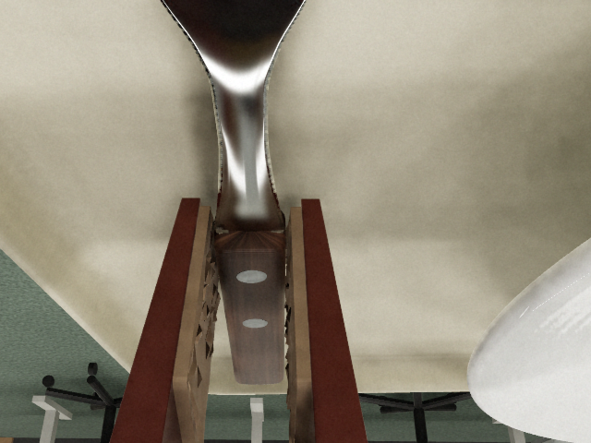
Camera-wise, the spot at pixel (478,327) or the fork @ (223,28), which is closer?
The fork @ (223,28)
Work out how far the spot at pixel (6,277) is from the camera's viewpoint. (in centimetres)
~173.5 centimetres
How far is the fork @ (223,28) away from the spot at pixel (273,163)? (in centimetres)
~4.6 centimetres
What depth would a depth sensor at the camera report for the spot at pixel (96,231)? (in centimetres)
~12.9 centimetres
